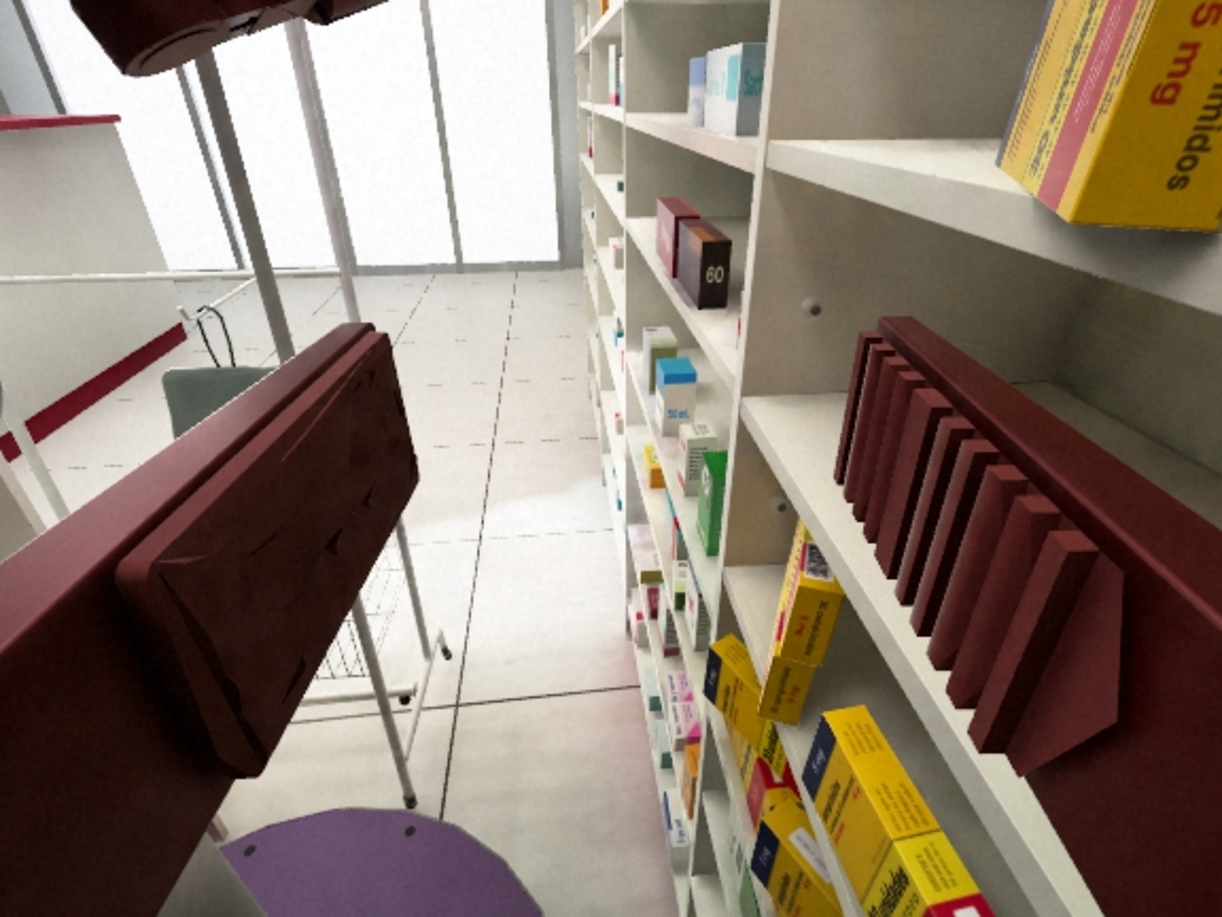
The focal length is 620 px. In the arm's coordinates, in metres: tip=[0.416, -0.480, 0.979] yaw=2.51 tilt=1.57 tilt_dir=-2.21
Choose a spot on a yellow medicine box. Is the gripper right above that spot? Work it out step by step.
Yellow medicine box: at (790, 678)
Where the gripper would land: below the image
Gap right in the image: about 0.087 m
Gap up in the image: about 0.158 m
Image right, in the arm's axes = (cos(yaw), sin(yaw)) = (cos(2.51), sin(2.51)) = (-0.807, 0.590)
Image up, in the arm's axes = (-sin(yaw), cos(yaw)) = (-0.590, -0.807)
Move = gap right * image right + gap up * image up = 0.087 * (-0.807, 0.590) + 0.158 * (-0.590, -0.807) = (-0.163, -0.076) m
Target = tip + move = (0.416, -0.480) + (-0.163, -0.076) = (0.253, -0.556) m
Length of the move = sqrt((-0.163)^2 + (-0.076)^2) = 0.180 m
Lined up (within 0.02 m)? 0.180 >= 0.02, so no
